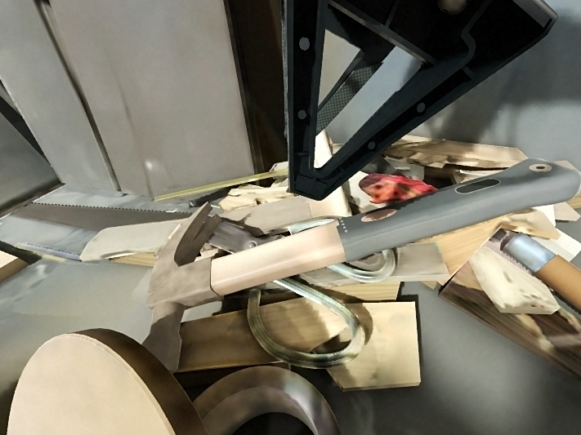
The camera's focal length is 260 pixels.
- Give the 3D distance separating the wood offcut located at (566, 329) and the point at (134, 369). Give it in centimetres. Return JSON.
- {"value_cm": 30.9}
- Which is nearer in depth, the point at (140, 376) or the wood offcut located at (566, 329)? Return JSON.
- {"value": "point at (140, 376)"}
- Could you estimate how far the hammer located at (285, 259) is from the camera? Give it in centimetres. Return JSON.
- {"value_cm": 20.4}
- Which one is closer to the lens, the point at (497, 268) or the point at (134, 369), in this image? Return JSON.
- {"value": "point at (134, 369)"}
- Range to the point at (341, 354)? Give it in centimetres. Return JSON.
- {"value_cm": 17.9}
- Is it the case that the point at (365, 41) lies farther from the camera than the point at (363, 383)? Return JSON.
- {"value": false}
